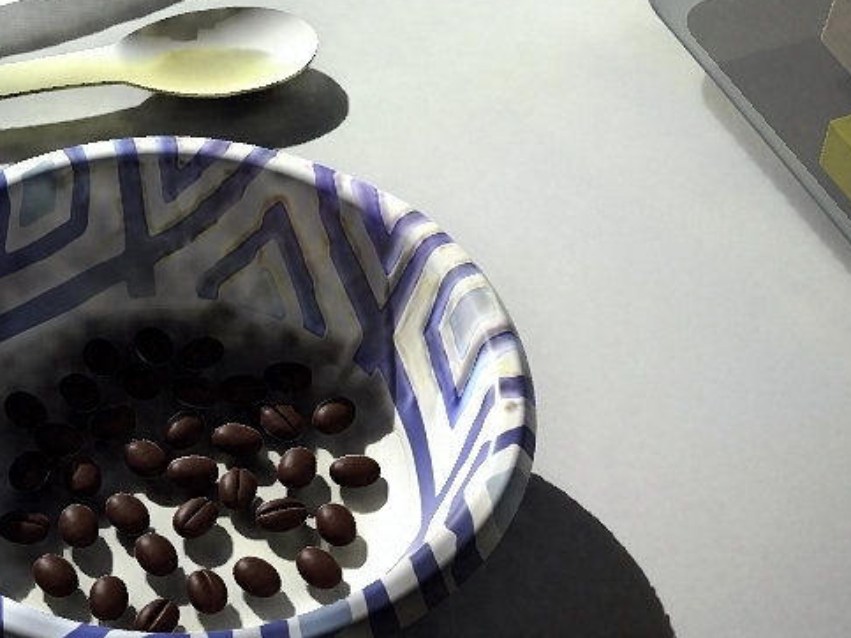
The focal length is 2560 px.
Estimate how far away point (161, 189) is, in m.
0.584
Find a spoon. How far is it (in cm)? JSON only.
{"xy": [217, 64], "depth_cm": 66.4}
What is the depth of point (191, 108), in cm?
65.4
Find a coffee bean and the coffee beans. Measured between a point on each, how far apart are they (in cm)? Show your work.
Coffee bean: pixel (293, 510), depth ≈ 54.3 cm
Coffee beans: pixel (23, 466), depth ≈ 55.1 cm
Offset across the image ≈ 5.8 cm
Depth offset = 55.1 - 54.3 = 0.8 cm
Straight-line distance = sqrt(offset across the image^2 + depth offset^2) = sqrt(5.8^2 + 0.8^2) = 5.9 cm
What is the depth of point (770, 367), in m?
0.587
